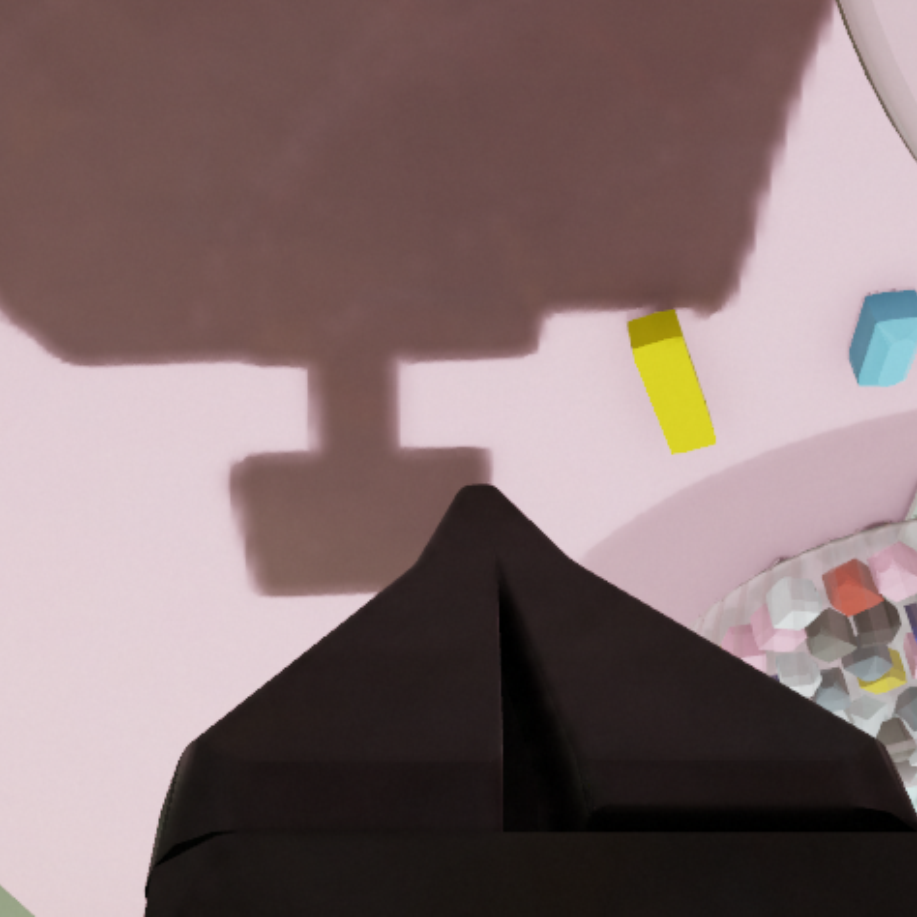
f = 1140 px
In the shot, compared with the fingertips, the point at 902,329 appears higher.
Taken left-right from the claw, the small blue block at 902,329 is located 2.5 inches right.
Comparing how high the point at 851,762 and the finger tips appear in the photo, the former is lower.
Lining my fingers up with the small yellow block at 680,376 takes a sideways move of 1.3 inches right.
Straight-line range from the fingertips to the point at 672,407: 2.1 inches.
